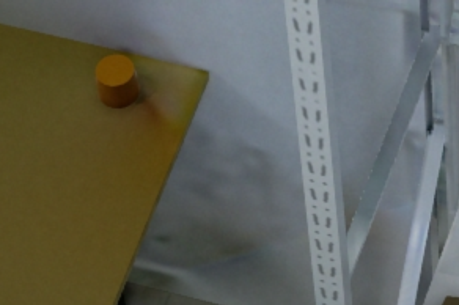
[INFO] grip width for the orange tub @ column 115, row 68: 0.06 m
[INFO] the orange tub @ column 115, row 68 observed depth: 4.66 m
